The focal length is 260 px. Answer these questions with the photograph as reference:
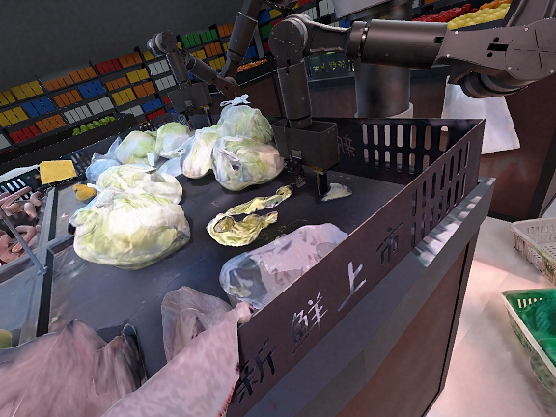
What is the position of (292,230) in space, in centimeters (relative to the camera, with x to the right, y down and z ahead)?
(2.7, 4.6, 55.8)

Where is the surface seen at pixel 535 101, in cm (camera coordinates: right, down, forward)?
(105.5, -44.5, 119.0)

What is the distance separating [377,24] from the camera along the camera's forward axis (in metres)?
0.40

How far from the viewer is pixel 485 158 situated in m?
1.43

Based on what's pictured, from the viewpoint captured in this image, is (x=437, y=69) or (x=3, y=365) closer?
(x=3, y=365)

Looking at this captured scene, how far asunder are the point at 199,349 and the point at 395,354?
0.43 metres

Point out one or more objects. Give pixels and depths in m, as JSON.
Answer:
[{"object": "bagged green cabbage", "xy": [248, 125], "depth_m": 0.739}, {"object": "pale green leaf scrap", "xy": [332, 193], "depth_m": 0.630}]

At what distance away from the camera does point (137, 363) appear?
1.177 feet

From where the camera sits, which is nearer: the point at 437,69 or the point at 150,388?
the point at 150,388

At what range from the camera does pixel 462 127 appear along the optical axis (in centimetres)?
46.5

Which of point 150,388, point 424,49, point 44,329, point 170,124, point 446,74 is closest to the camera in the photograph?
point 150,388

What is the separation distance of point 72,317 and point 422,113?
5.813 ft

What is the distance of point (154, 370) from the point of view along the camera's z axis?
359 millimetres

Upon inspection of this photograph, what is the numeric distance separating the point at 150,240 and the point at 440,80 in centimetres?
155.8

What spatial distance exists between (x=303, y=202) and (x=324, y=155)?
180 mm

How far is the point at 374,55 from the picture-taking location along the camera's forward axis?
41.9 cm

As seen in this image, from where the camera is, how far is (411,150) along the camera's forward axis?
1.791 ft

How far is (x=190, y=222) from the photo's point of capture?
0.68 meters
